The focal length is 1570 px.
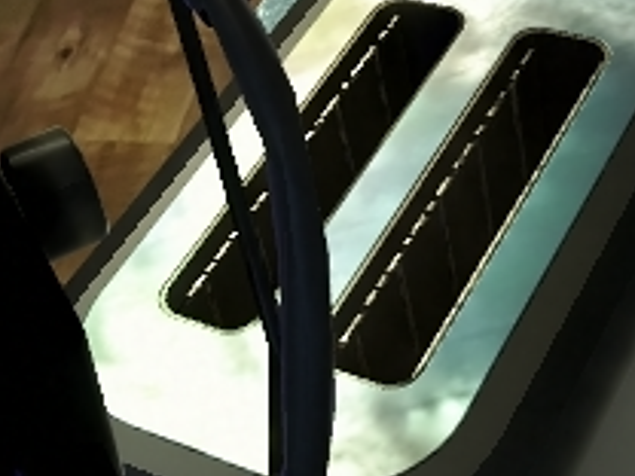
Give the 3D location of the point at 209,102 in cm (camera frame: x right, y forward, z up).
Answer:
(-2.2, 32.5, 2.8)

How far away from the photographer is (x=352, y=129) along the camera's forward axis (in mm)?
479

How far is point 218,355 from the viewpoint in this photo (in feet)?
1.292

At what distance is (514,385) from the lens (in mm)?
371

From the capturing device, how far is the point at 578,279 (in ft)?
1.276

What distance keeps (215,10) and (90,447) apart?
77 millimetres

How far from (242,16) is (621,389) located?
25.3 centimetres

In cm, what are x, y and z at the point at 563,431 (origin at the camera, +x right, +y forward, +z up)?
(5.7, 36.7, -4.5)

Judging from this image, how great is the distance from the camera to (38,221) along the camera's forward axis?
23.6 centimetres

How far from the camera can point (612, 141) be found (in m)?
0.417

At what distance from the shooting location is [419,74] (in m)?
0.495

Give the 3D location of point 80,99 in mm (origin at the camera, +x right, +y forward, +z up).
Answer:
(-329, 2198, 194)

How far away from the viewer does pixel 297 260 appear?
0.510ft

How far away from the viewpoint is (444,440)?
0.364 metres
